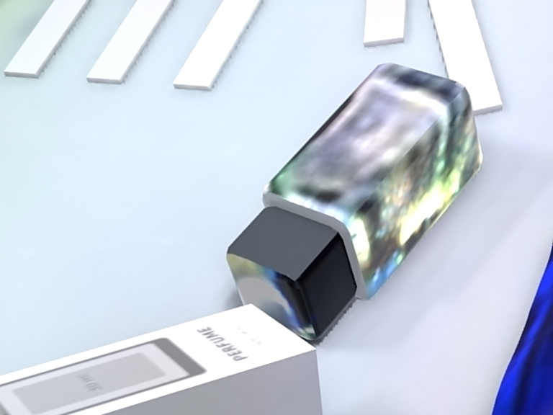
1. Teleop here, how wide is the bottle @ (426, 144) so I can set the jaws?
5.0 cm
